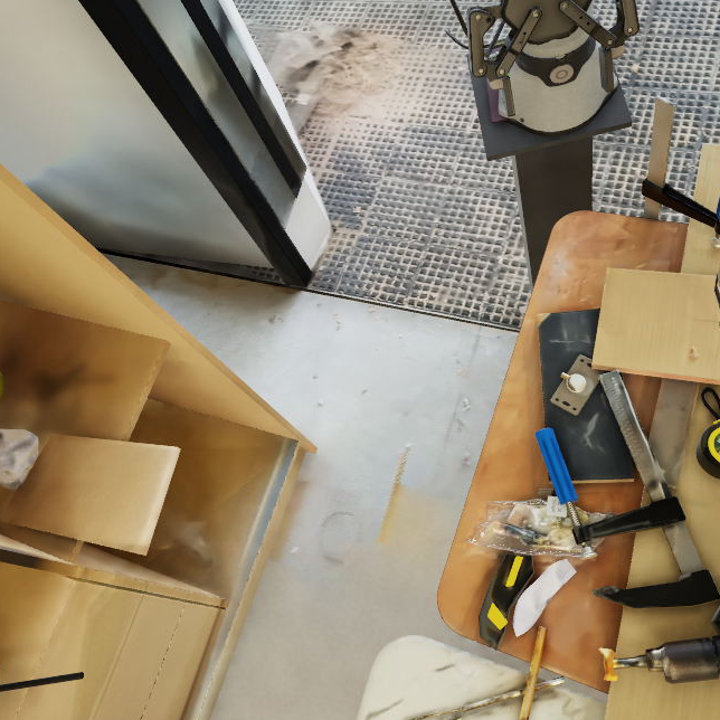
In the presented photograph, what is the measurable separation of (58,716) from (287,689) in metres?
0.637

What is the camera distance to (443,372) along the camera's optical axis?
6.366ft

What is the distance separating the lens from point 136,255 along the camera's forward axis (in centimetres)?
235.3

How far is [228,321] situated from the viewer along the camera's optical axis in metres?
2.185

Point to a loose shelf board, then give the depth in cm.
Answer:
(60, 485), 125.5 cm

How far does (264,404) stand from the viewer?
1613 mm

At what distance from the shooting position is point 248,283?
2.221 meters

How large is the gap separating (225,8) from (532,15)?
1.404 m

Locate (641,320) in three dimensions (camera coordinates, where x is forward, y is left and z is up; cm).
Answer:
(98.3, -37.3, 5.3)

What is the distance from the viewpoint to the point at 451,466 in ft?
6.032

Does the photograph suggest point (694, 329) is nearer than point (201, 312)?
Yes

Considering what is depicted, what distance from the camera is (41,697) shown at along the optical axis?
1174 millimetres

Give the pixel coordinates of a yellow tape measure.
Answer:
(714,454)

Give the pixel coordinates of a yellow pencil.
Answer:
(540, 649)

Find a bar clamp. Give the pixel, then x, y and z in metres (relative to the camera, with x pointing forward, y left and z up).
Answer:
(662, 508), at (0.893, -0.361, -0.177)

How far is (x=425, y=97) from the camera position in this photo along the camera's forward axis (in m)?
2.366

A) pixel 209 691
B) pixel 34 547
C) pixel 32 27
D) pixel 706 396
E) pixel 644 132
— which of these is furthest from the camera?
pixel 644 132

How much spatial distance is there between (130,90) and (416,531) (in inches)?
47.59

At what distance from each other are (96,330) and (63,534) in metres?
0.382

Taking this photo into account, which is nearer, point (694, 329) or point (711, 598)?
point (711, 598)

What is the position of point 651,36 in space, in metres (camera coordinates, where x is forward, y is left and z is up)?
(2.249, -0.893, 0.994)
